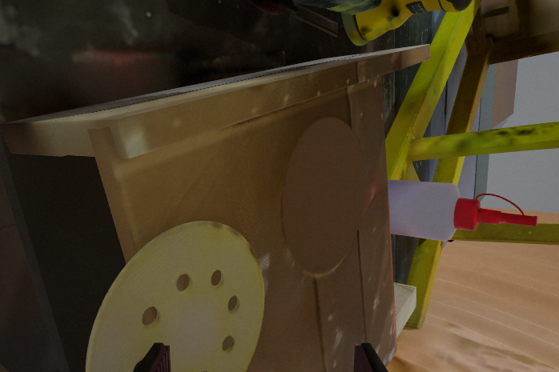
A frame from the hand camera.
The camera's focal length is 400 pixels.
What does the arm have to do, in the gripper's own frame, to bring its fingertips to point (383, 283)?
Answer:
12.3 cm right, 5.5 cm down, 23.2 cm forward
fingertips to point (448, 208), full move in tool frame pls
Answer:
17.8 cm right, 3.0 cm up, 21.4 cm forward
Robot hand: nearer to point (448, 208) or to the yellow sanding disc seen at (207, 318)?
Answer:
The yellow sanding disc
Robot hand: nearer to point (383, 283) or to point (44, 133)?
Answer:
Point (44, 133)
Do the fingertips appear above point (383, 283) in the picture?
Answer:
No
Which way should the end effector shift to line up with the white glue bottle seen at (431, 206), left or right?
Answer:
Right
